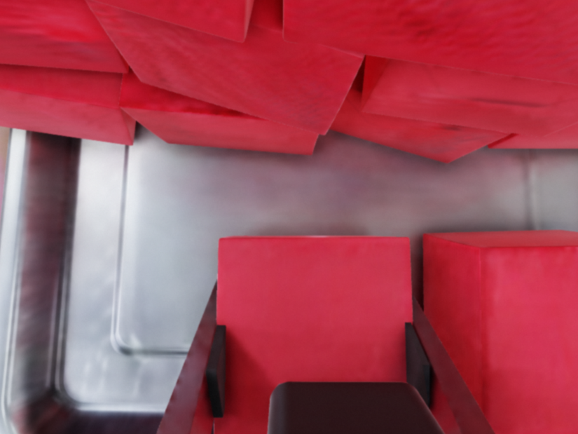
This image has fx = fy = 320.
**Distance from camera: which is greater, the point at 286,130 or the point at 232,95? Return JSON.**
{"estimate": "point at 286,130"}

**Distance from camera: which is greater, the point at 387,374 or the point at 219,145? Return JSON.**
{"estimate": "point at 219,145"}

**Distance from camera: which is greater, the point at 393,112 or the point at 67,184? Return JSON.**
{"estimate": "point at 67,184"}

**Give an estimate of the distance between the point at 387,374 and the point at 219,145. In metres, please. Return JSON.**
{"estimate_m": 0.121}

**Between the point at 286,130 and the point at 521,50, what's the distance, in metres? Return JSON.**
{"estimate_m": 0.080}

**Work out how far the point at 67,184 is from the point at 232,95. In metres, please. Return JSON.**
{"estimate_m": 0.115}

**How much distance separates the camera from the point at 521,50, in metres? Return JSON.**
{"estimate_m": 0.061}

